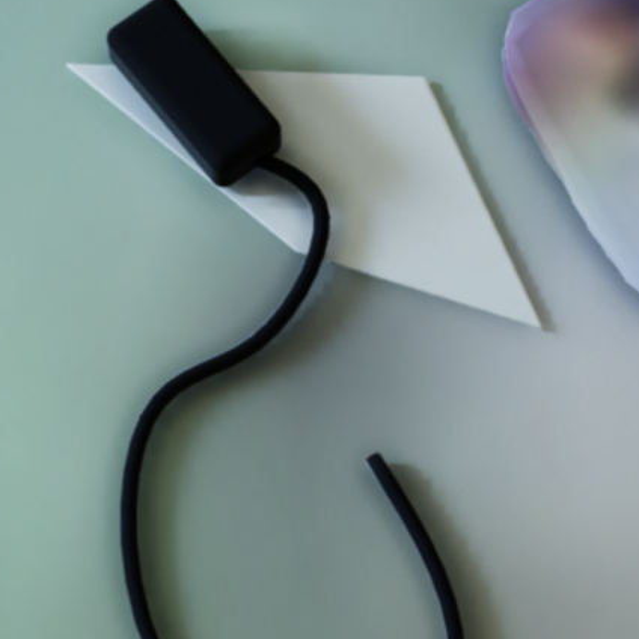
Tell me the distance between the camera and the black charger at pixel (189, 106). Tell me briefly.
Estimated at 5.6ft.
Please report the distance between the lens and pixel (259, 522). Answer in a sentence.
It's roughly 5.5ft from the lens.
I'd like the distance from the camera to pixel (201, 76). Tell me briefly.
5.7ft or so.
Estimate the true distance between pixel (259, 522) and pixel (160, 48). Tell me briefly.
Around 0.6ft, point to point.
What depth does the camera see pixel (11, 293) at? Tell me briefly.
5.6ft, roughly.
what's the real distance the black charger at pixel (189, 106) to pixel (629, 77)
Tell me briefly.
About 0.5ft apart.
